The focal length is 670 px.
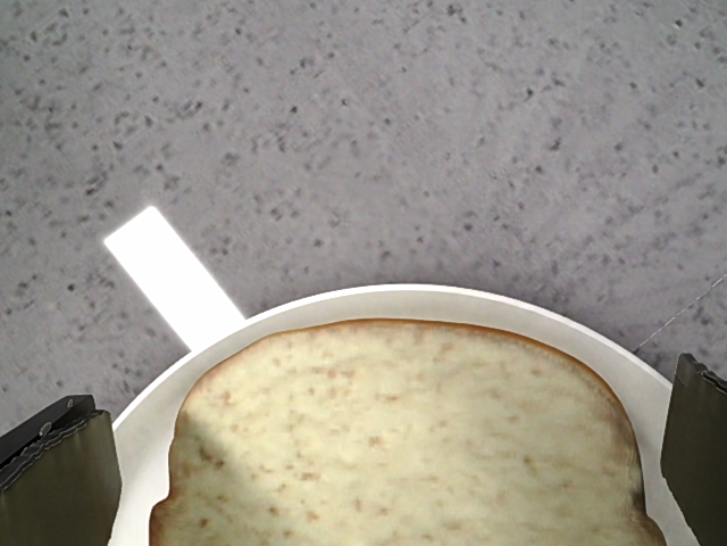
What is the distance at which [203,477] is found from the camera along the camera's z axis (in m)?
0.138

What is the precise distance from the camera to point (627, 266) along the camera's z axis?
0.177 metres

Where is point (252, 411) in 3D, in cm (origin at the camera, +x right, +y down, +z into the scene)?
(-2.3, 2.9, 13.9)

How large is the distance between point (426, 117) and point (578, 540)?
0.372 feet

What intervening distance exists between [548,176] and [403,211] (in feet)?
0.132

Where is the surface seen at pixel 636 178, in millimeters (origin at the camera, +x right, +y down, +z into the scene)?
(74, -26, 180)

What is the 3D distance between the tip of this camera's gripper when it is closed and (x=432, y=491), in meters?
0.023

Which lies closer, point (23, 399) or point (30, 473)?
point (30, 473)

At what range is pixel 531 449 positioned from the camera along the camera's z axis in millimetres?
134

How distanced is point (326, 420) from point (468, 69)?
107 mm

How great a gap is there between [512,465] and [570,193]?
0.263 ft

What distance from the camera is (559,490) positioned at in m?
0.133

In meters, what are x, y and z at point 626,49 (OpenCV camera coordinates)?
(0.073, -0.062, 0.185)

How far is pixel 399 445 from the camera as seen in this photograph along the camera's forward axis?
136 mm

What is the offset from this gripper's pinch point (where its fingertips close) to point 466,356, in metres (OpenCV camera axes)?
(0.018, -0.010, 0.015)

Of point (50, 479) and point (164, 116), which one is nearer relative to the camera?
point (50, 479)

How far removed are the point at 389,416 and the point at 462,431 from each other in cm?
1.5

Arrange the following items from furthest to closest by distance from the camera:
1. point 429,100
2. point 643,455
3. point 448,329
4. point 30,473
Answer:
point 429,100 > point 643,455 > point 448,329 > point 30,473

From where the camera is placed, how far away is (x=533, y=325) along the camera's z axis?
0.159 meters

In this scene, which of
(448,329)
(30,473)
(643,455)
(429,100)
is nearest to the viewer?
(30,473)

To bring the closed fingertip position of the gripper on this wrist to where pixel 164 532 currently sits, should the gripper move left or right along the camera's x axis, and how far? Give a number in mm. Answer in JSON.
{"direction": "left", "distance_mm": 44}

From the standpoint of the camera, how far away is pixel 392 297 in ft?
0.525

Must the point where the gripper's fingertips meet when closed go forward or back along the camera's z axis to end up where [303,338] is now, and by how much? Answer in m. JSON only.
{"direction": "forward", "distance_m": 0.018}

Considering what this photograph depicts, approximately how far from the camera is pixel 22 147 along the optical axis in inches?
7.65

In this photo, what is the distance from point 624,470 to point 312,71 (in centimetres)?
13.1

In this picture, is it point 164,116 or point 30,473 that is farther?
point 164,116

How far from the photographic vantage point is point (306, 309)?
16.1cm
